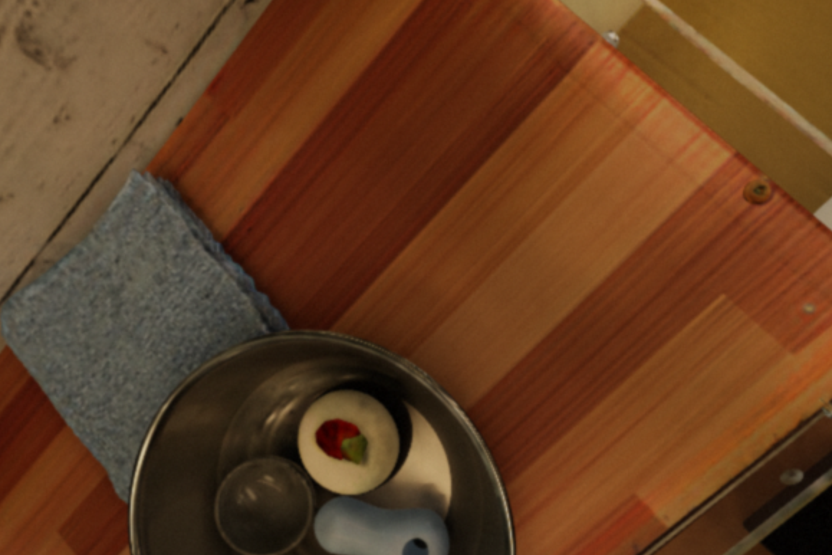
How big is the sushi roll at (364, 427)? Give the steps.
True span ≈ 3.7 cm
Opposite edges: (314, 478), (397, 395)
Span in the image = √((397 - 314)² + (478 - 395)²) = 117 px
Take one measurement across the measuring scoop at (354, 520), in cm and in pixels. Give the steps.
True span ≈ 8.5 cm
Opposite edges: (215, 499), (448, 535)
Span in the image = √((448 - 215)² + (535 - 499)²) = 236 px
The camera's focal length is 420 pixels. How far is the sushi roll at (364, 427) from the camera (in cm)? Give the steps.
Distance = focal length · true span / span in the image = 420 · 3.7 / 117 = 13.3 cm
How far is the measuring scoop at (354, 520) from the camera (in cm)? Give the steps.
Distance = focal length · true span / span in the image = 420 · 8.5 / 236 = 15.1 cm
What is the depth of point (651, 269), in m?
0.14
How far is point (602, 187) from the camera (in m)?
0.14
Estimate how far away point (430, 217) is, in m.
0.15
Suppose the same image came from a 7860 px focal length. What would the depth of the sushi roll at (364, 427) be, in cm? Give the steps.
Distance = focal length · true span / span in the image = 7860 · 3.7 / 117 = 248.6 cm
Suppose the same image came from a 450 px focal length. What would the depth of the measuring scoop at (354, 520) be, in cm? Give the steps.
Distance = focal length · true span / span in the image = 450 · 8.5 / 236 = 16.2 cm
